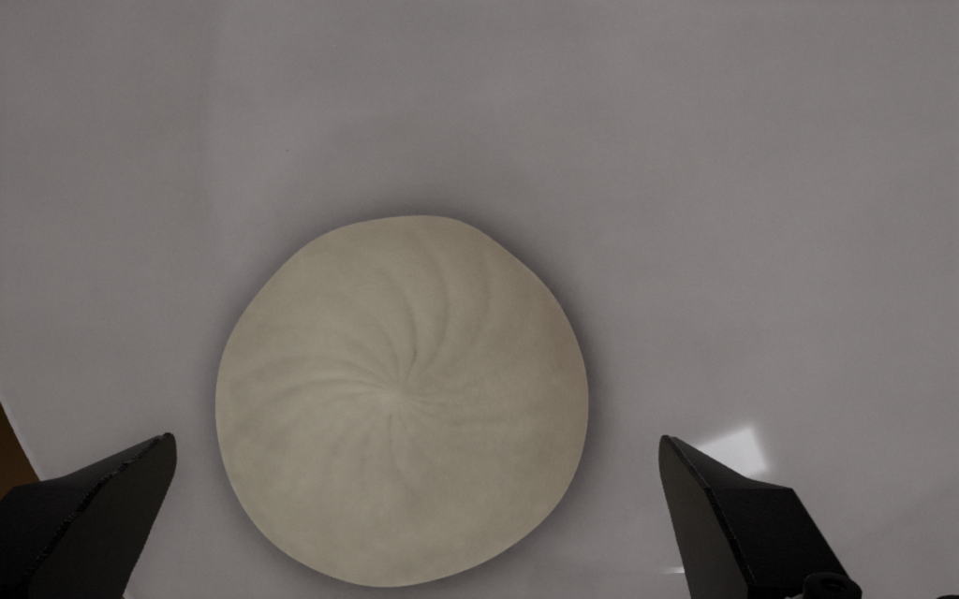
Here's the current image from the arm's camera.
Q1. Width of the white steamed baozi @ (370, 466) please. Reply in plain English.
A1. Somewhere near 0.073 metres.

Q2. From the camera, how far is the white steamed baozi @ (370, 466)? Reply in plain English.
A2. Maybe 0.178 metres.

